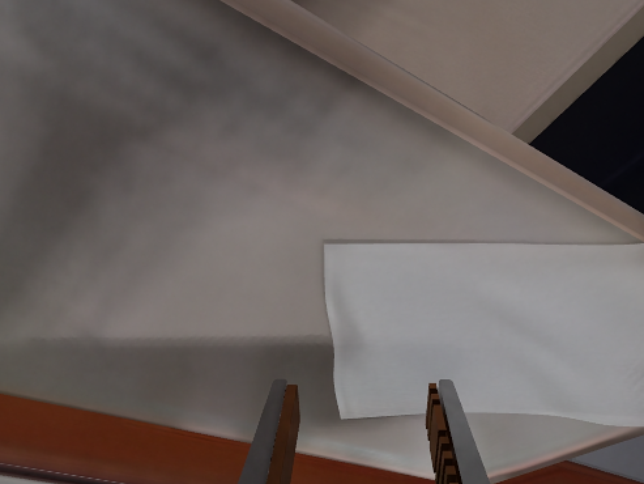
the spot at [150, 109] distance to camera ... 8.2 centimeters.
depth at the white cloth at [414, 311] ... 11.0 centimeters.
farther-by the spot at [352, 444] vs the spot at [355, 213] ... 10.1 centimeters.
